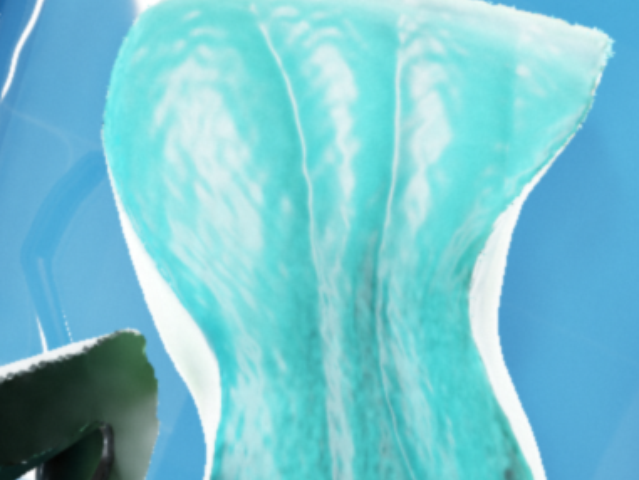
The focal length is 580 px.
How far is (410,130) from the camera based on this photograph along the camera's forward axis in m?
0.079

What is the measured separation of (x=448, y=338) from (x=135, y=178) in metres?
0.049

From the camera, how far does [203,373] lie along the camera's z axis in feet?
0.321

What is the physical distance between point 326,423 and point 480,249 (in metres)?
0.033

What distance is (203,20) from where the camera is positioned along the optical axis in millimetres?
87

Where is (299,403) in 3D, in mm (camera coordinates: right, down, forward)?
(-3, 23, 80)

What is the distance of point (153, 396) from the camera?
91mm

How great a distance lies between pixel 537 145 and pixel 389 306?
30 mm

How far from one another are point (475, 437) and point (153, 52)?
0.070 meters

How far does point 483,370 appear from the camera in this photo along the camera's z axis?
7.8 centimetres

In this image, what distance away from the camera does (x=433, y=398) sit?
0.076m

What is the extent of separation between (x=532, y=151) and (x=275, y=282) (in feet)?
0.129

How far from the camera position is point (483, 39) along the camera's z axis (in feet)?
0.257

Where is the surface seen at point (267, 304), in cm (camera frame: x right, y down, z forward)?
(-0.7, 0.9, 8.0)

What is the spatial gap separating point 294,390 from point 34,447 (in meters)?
0.031

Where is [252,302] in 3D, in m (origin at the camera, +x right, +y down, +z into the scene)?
(-0.009, 0.009, 0.080)

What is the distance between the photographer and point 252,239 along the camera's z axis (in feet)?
0.264

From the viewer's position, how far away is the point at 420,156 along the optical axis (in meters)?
0.078
